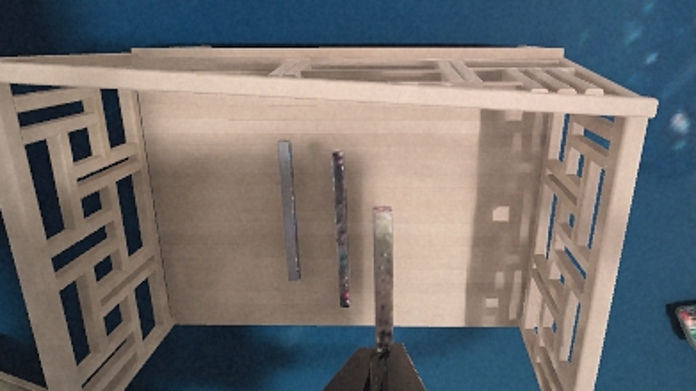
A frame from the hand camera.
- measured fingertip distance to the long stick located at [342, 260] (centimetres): 5.7
